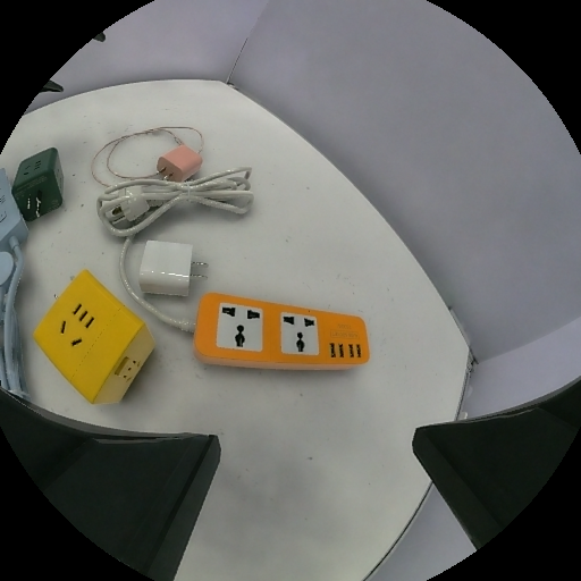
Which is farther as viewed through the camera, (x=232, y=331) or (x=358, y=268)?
(x=358, y=268)

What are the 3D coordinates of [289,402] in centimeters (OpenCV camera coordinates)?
(-0.1, 10.0, 18.0)

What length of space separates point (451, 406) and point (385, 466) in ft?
0.653

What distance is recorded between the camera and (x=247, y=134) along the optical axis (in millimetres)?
354

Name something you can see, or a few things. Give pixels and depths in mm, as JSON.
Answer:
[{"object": "dark green plug adapter", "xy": [57, 202], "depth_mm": 130}, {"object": "pink plug", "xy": [176, 158], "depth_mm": 206}, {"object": "orange power strip", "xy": [340, 344], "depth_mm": 195}, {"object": "white plug charger", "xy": [167, 269], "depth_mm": 154}, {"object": "yellow cube socket", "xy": [103, 355], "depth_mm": 84}]

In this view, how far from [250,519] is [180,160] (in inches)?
14.68

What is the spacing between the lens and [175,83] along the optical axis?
1.228 feet

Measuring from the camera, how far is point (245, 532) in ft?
0.335

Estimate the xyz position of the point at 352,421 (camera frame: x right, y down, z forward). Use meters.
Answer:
(0.064, 0.137, 0.196)

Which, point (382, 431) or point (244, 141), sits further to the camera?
point (244, 141)

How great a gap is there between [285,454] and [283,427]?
0.086 feet

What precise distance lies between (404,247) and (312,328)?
13.35 inches

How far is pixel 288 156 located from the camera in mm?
373

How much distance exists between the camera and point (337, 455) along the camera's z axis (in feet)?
0.564

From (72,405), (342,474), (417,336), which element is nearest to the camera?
(72,405)

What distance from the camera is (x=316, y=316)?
0.195 metres

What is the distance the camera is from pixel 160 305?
0.166 metres

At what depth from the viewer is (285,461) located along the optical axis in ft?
0.498
